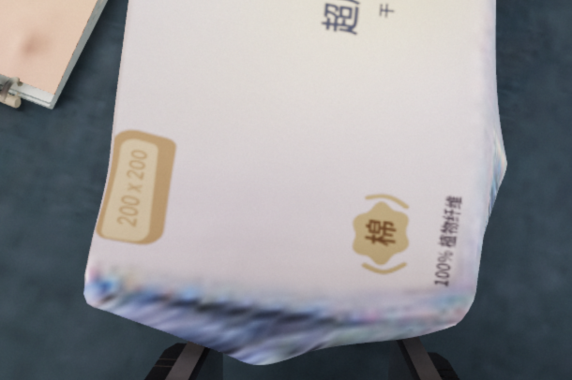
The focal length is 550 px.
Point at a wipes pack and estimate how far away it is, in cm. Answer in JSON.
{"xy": [344, 133], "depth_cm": 13.3}
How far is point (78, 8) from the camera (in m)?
0.23
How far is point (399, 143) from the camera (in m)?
0.13
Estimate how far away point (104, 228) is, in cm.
12.8
